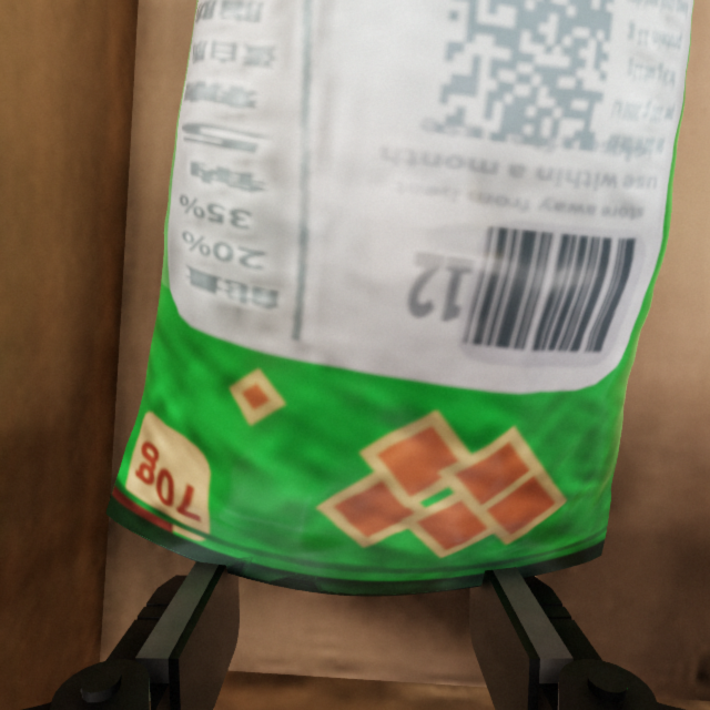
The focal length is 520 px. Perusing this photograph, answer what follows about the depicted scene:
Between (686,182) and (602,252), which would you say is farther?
(686,182)

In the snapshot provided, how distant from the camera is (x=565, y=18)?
0.076m

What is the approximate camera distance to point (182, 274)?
0.323 feet

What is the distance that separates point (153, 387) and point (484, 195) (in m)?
0.072

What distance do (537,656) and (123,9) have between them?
178 millimetres

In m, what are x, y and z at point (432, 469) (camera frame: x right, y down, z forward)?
(0.013, 0.020, 0.090)

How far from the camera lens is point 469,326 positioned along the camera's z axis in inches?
3.16

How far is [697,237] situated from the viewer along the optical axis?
6.04 inches

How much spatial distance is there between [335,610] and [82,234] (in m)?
0.127

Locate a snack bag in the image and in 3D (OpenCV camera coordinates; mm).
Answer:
(418, 255), at (10, -15, 79)

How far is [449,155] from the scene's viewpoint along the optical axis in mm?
77

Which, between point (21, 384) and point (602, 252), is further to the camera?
point (21, 384)

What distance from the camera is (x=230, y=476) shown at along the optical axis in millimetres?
94

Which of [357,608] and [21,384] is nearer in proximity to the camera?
[21,384]

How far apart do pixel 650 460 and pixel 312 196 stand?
0.438 feet

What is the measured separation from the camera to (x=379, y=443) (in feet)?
0.292

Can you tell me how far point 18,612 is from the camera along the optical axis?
0.118 m

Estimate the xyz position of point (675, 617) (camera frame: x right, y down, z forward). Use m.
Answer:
(0.097, 0.080, 0.159)
